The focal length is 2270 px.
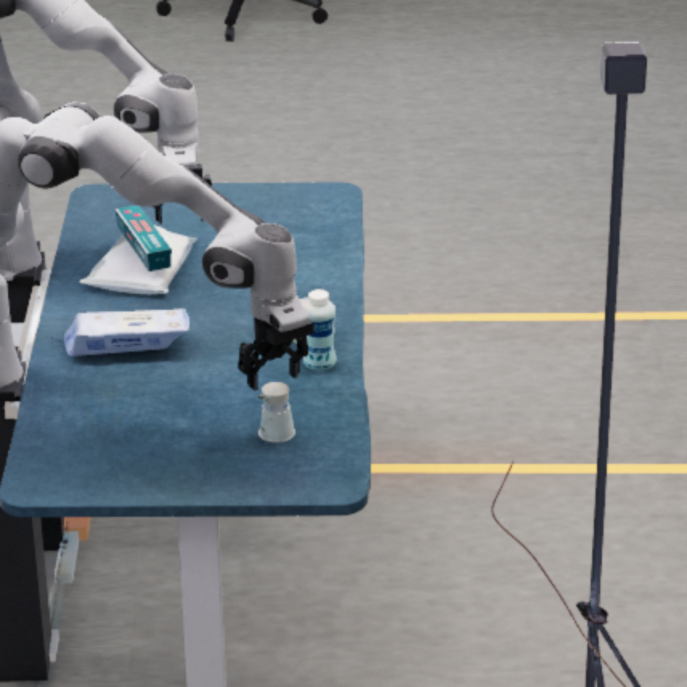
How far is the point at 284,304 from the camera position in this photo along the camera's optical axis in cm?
436.0

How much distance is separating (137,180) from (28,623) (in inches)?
47.06

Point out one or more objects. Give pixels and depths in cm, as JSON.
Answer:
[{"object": "teal wafer box", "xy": [130, 219], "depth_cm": 516.4}, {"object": "paper cup", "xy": [272, 432], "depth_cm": 452.4}, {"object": "white pouch", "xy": [121, 264], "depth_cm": 510.7}, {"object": "tissue pack", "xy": [93, 333], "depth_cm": 478.2}]

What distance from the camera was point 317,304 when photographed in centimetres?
470.3

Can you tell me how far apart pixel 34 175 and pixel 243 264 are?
0.43 metres

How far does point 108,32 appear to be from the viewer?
4.88 meters

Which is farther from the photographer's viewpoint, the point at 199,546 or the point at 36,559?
the point at 36,559

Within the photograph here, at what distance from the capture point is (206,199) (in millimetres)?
4415

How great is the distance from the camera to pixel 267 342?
14.516ft

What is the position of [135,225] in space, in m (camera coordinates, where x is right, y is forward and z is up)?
(-0.470, 5.140, 0.267)

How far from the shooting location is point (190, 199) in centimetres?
441.9

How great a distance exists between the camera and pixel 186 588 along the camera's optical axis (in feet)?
15.15

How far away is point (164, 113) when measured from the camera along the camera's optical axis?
190.49 inches

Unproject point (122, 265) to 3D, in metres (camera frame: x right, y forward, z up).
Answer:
(-0.495, 5.101, 0.175)

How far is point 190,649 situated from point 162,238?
3.149 ft

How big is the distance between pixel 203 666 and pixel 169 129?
114.0 cm

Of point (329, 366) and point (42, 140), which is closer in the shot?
point (42, 140)

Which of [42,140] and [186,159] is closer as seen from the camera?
[42,140]
